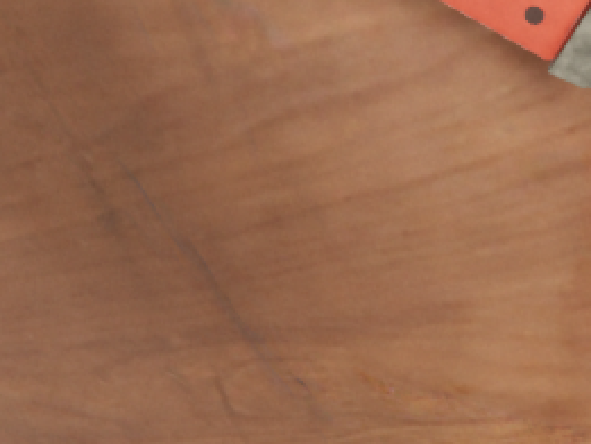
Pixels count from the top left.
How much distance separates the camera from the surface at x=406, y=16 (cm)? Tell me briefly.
The surface at x=406, y=16 is at a depth of 19.0 centimeters.

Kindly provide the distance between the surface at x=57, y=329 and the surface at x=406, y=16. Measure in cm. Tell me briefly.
The straight-line distance between the surface at x=57, y=329 and the surface at x=406, y=16 is 13.6 centimeters.

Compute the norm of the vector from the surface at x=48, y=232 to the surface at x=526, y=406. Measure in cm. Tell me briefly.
From the surface at x=48, y=232 to the surface at x=526, y=406 it is 11.9 centimeters.

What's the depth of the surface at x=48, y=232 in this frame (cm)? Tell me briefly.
The depth of the surface at x=48, y=232 is 25.8 centimeters.

